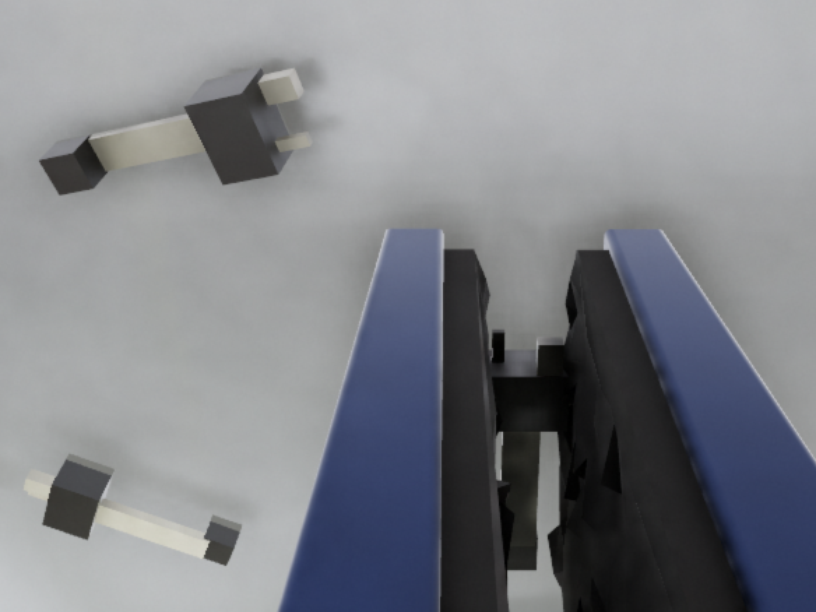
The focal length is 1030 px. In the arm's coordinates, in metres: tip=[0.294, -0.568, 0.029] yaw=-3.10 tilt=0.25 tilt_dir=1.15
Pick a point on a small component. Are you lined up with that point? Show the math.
Small component: at (67, 510)
Spot straight below the gripper: (524, 353)
Error right in the image ≈ -0.038 m
Error up in the image ≈ -0.018 m
Image right, in the arm's axes = (cos(yaw), sin(yaw)) = (cos(-3.10), sin(-3.10)) = (-0.999, -0.042)
Image up, in the arm's axes = (-sin(yaw), cos(yaw)) = (0.042, -0.999)
Move = error right * image right + error up * image up = -0.038 * (-0.999, -0.042) + (-0.018) * (0.042, -0.999) = (0.037, 0.020) m
New position = tip + move = (0.294, -0.568) + (0.037, 0.020) = (0.331, -0.548) m
Distance to move = sqrt(0.037^2 + 0.020^2) = 0.042 m
Lined up (within 0.02 m)? 0.042 >= 0.02, so no
